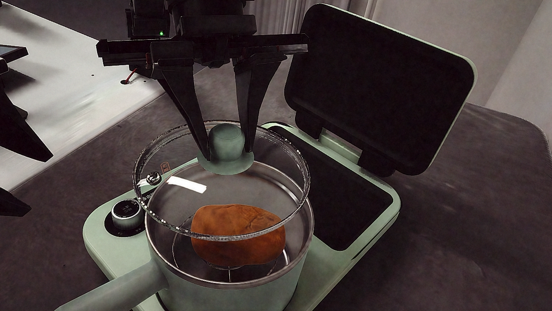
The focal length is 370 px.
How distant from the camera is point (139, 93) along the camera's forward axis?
0.745 m

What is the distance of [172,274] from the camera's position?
11.92 inches

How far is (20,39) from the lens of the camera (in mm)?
828

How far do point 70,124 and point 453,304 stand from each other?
651 millimetres

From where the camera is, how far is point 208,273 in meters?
0.391

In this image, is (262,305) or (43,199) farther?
(43,199)

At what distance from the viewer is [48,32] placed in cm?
87.5

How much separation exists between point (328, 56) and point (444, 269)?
1.124 feet

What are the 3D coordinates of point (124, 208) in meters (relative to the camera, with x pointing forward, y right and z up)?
(0.423, -0.173, -0.060)

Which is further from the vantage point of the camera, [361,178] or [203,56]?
[361,178]

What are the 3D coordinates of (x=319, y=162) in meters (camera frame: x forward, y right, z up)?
(0.577, 0.068, -0.010)

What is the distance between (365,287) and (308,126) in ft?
0.834

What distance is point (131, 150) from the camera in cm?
61.6

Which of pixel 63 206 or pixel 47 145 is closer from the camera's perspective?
pixel 63 206

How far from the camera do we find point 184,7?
0.911 ft

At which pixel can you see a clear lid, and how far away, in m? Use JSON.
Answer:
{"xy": [216, 189], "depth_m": 0.296}

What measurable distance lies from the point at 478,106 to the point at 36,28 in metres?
1.071

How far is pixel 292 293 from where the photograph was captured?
37.1 cm
